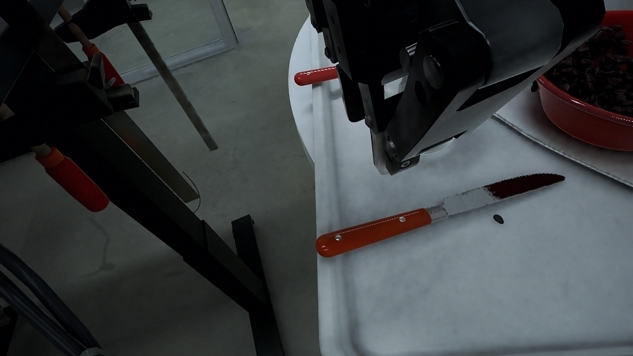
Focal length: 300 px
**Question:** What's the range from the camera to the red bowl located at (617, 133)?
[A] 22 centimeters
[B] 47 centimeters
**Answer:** [A] 22 centimeters

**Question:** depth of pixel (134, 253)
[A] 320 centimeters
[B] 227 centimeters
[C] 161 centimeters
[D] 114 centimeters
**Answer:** [D] 114 centimeters

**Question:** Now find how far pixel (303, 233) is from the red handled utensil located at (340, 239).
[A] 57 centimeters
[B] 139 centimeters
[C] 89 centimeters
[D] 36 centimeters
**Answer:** [C] 89 centimeters

